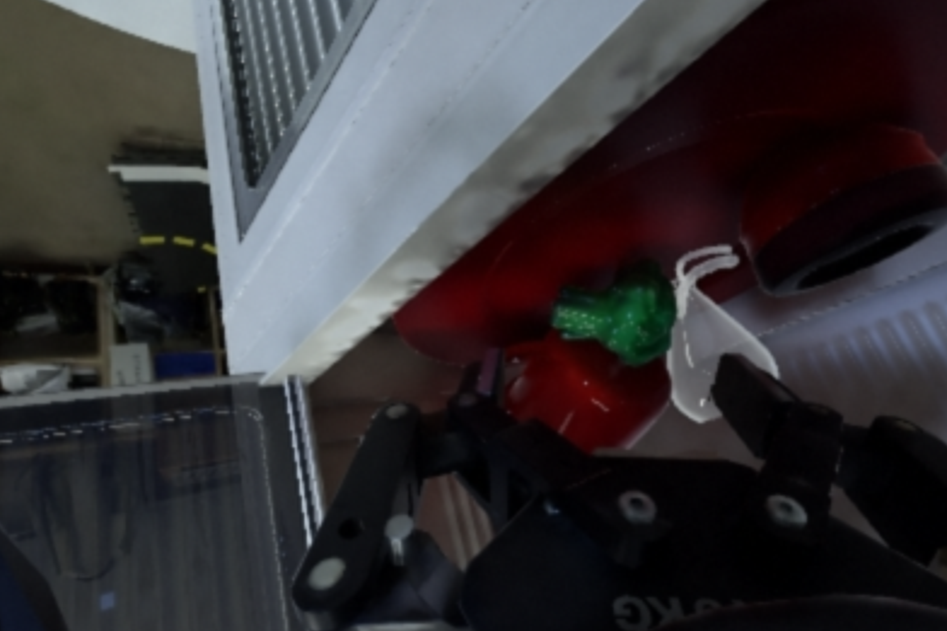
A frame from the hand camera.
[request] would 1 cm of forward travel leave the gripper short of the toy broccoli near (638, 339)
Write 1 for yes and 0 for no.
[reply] 1
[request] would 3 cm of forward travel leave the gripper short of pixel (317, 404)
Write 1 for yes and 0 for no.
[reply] 0
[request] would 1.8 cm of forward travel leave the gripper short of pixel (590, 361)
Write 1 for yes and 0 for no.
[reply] 1
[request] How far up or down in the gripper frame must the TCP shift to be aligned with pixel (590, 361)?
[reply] down 1.6 cm
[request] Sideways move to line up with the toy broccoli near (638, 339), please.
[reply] right 2.1 cm
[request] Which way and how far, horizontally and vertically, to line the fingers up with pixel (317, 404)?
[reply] left 13.2 cm, down 2.9 cm
